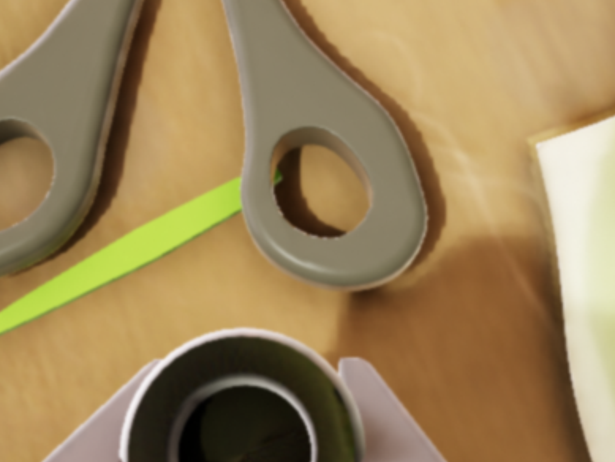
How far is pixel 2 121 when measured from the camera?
16.8cm

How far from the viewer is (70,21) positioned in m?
0.172

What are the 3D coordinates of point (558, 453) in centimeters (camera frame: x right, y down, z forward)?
(4.0, 3.5, 16.6)

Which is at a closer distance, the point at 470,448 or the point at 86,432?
the point at 86,432

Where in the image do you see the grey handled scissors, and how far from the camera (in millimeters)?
[78,90], 169 millimeters

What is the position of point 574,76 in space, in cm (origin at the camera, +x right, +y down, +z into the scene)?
(4.7, -2.7, 18.1)

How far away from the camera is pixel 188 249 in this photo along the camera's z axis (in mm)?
173

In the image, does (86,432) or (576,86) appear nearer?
(86,432)

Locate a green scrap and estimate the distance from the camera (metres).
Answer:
(152,244), 0.170 metres

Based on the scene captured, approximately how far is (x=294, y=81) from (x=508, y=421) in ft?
0.212

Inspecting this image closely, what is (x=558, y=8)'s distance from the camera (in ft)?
0.605

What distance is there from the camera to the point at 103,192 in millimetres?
175

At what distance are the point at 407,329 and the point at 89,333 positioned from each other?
0.171 feet

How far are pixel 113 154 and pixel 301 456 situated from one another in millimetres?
101

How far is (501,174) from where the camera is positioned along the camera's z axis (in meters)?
0.177

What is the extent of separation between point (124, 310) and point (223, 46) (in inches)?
1.96

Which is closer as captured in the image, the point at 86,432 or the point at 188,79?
the point at 86,432

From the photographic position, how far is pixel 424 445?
0.281 ft

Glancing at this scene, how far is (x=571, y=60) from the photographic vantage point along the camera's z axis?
182 millimetres
